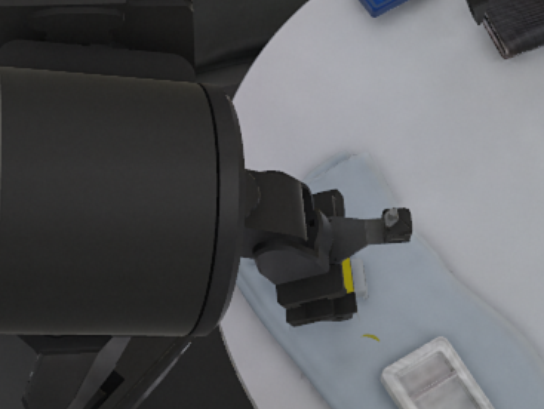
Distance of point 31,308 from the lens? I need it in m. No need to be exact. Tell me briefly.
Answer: Somewhere near 0.5 m.
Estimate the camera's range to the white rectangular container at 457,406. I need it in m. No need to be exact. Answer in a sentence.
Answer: The depth is 1.2 m.
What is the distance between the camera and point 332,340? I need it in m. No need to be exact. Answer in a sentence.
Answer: The depth is 1.2 m.
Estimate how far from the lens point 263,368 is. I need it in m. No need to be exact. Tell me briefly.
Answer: Around 1.2 m.
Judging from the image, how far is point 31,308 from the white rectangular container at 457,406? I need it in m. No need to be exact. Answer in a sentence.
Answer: It comes to 0.7 m.
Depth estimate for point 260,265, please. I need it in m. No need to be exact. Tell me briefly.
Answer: About 1.1 m from the camera.
